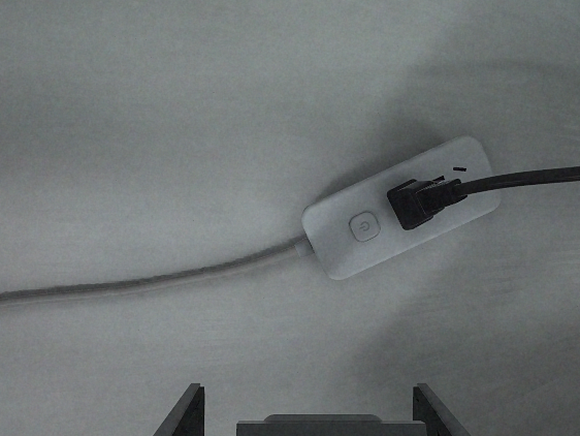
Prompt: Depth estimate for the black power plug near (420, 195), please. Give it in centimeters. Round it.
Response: 16 centimeters

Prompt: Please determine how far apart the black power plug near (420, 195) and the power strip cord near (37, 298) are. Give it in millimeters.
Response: 247 millimeters

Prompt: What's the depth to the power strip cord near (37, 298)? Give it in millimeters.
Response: 213 millimeters

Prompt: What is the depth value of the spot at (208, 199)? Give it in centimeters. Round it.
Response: 22 centimeters

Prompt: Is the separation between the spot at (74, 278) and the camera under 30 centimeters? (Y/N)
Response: Y

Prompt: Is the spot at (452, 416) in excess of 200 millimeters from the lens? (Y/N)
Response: N

